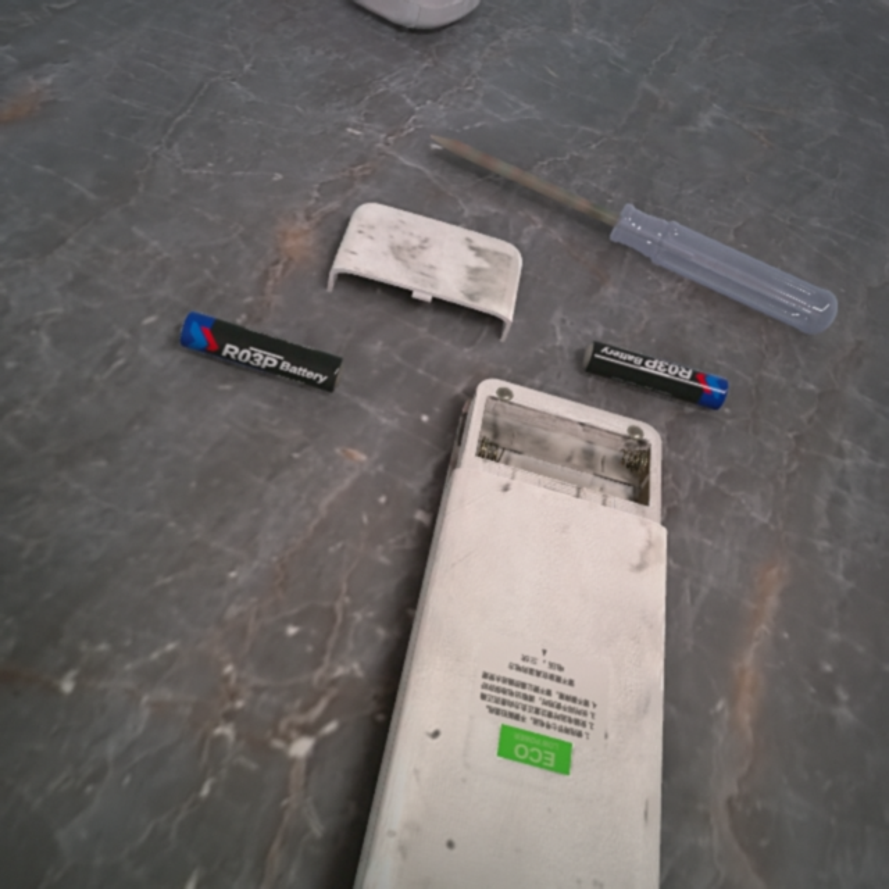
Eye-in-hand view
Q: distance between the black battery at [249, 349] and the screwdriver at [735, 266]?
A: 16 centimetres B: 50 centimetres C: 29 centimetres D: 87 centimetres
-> A
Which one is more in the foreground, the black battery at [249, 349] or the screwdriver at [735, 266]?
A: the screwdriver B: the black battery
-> B
